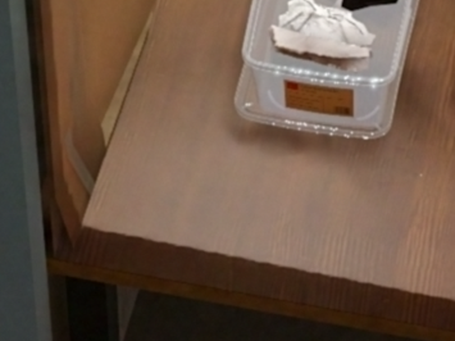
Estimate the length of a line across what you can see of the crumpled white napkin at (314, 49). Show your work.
Actual size ≈ 12.5 cm
Endpoints: (270, 39), (368, 62)
Size in the image = √((368 − 270)² + (62 − 39)²) = 101 px
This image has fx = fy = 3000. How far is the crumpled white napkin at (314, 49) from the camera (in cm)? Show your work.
Distance from the camera = focal length × actual size / size in the image = 3000 × 12.5 / 101 = 371.3 cm
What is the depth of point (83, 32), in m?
3.473
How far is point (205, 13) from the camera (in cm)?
376.8
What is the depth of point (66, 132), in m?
3.456
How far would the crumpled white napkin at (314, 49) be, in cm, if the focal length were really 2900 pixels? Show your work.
Distance from the camera = focal length × actual size / size in the image = 2900 × 12.5 / 101 = 358.9 cm
